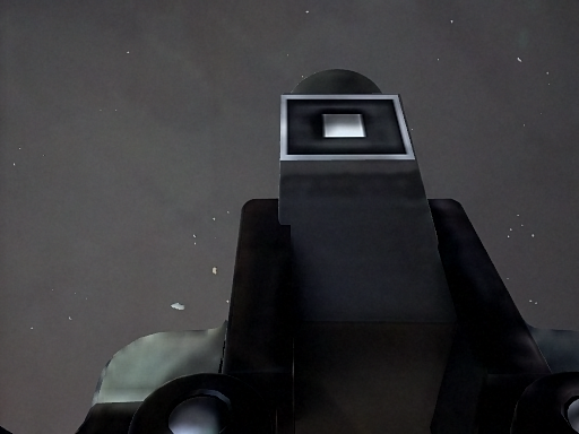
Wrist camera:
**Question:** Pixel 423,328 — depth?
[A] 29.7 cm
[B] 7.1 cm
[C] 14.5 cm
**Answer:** [B]

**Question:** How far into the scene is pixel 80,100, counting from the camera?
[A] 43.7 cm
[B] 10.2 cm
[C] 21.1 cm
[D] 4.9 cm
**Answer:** [C]

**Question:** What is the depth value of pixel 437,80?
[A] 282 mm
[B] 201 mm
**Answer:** [B]

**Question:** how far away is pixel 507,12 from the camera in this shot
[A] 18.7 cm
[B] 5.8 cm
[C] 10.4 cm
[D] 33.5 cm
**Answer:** [A]

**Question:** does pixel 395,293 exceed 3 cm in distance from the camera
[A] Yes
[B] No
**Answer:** [A]

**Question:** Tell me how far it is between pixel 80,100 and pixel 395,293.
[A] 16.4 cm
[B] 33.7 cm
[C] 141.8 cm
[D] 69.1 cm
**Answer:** [A]

